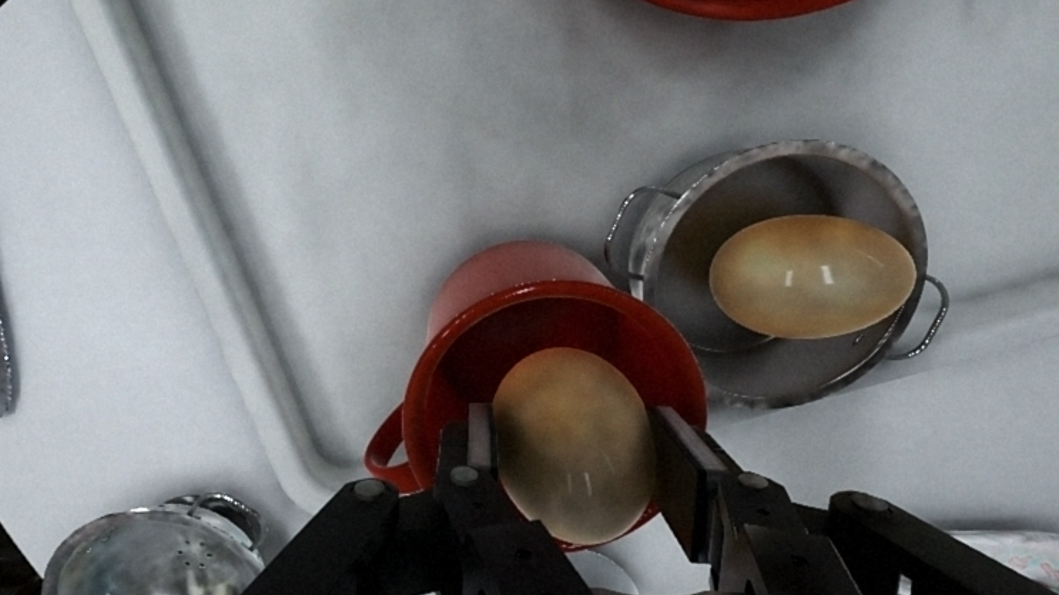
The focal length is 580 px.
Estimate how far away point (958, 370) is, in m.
0.26
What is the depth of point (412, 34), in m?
0.22
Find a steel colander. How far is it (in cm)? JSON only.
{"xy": [123, 560], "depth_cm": 27.3}
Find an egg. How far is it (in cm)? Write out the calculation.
Location: (572, 429)
Edge pixels: (565, 347), (584, 544)
Size in the image = sqrt((584 - 565)**2 + (544 - 347)**2) = 198 px
Real size ~ 5.1 cm
Distance from the camera = focal length * real size / size in the image = 580 * 5.1 / 198 = 14.9 cm
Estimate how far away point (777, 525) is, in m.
0.10
